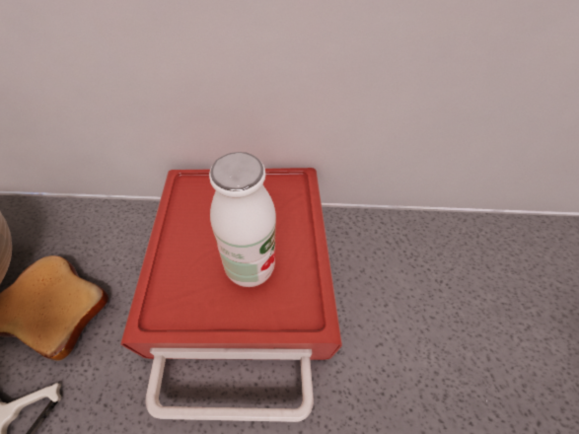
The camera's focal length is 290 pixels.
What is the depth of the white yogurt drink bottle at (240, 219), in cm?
21.5
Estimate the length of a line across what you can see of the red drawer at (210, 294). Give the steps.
Real span ≈ 19.1 cm
Endpoints: (134, 294), (334, 294)
Apparent span = 334 − 134 = 200 px
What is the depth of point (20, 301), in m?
0.340
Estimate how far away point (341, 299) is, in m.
0.352
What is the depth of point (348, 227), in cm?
41.4
